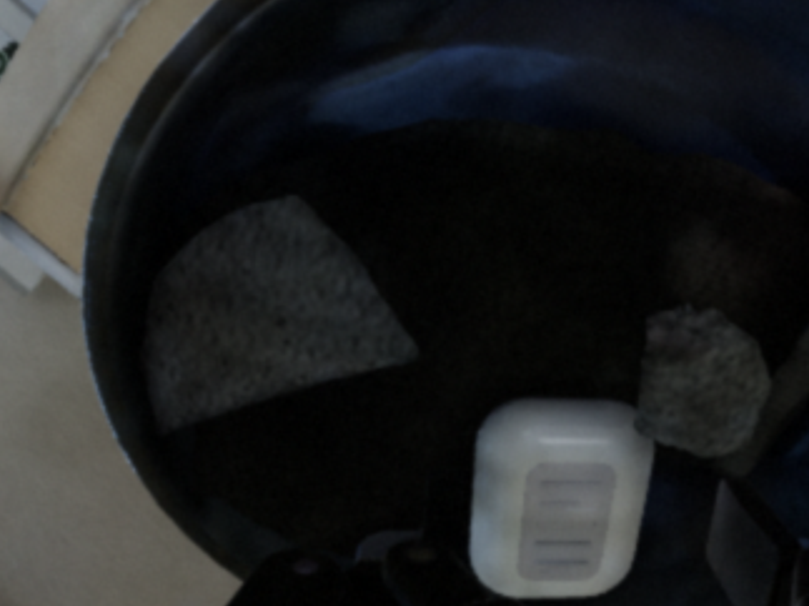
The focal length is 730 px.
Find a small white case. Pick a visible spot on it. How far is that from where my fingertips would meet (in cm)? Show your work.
Where the fingertips would meet: pixel (585, 503), depth ~ 17.2 cm
Small white case: pixel (577, 474), depth ~ 17.3 cm
Ahead = object depth - fingertip depth = 17.3 - 17.2 = 0.1 cm
Right of the fingertips ~ -0.2 cm
Down from the fingertips ~ -0.7 cm
Straight-line distance = sqrt(ahead**2 + right**2 + down**2) = sqrt(0.1**2 + (-0.2)**2 + (-0.7)**2) = 0.7 cm
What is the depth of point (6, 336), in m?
0.288
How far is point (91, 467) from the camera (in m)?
0.302
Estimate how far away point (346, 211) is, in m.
0.144
